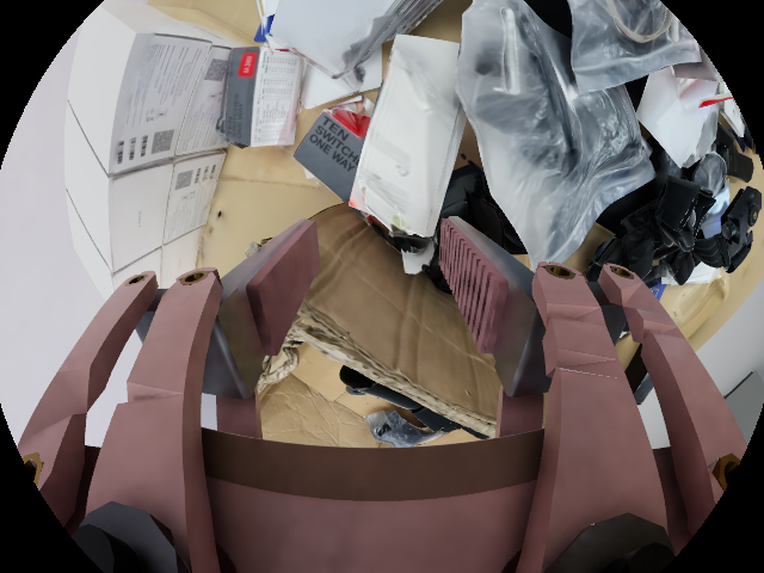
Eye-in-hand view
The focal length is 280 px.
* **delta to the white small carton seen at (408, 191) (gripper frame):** 1.4 cm right, 1.6 cm up and 2.5 cm forward.
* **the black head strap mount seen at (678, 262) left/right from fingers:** 28.7 cm right.
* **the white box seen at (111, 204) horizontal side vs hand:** Left.
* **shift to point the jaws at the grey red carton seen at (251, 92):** 11.3 cm left and 10.2 cm up.
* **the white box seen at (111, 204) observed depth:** 15.8 cm.
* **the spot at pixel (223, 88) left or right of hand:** Left.
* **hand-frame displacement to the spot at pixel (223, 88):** 16.1 cm left, 12.4 cm up and 16.5 cm forward.
